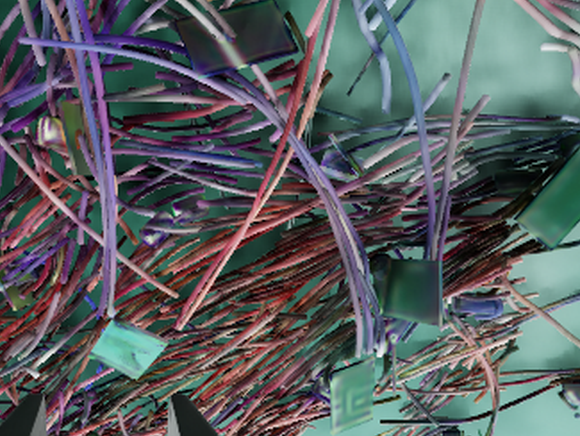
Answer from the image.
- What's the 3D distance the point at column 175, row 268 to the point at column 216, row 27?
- 7.1 cm
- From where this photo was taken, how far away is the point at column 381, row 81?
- 17.2 cm
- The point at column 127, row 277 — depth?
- 17.0 cm
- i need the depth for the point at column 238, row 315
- 20.1 cm
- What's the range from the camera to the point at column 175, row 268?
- 17.2 cm
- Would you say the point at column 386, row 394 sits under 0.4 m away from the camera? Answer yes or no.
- yes
